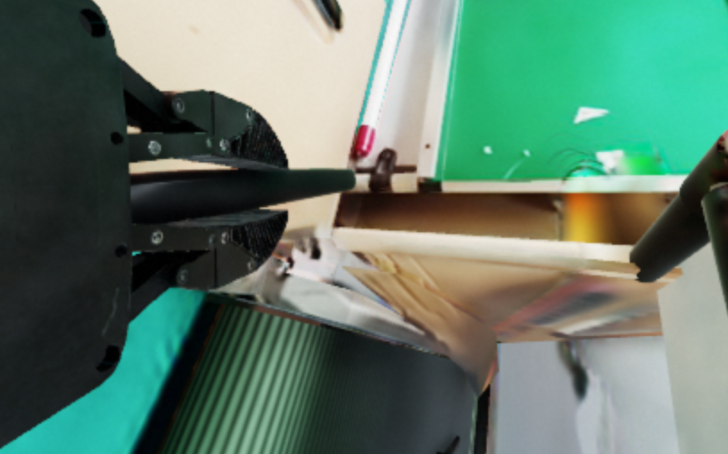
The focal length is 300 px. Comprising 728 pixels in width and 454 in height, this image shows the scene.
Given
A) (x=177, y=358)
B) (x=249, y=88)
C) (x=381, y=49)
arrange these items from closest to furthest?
1. (x=177, y=358)
2. (x=249, y=88)
3. (x=381, y=49)

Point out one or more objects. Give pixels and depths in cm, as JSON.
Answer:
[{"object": "white strip", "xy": [396, 27], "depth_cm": 47.4}]

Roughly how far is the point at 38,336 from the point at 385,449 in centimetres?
37.4

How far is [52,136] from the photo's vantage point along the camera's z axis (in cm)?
5.8

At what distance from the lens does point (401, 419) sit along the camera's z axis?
38.9 cm

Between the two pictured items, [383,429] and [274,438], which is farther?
[383,429]

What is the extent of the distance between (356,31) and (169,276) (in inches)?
16.04

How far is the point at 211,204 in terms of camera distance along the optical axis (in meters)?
0.157

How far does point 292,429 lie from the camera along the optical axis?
0.210 m

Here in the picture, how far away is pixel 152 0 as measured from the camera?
0.189 m

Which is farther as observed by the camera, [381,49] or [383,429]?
[381,49]

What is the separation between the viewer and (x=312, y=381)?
0.224m

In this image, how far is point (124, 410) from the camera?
207 millimetres

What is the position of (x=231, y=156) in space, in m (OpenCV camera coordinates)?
(-0.055, -0.031, 0.131)

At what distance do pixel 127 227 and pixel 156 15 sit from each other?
7.67 inches

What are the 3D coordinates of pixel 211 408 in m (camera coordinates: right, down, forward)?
(-0.086, 0.103, 0.191)

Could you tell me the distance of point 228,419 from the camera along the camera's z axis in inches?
7.44

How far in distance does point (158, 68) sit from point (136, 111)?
5.16 inches
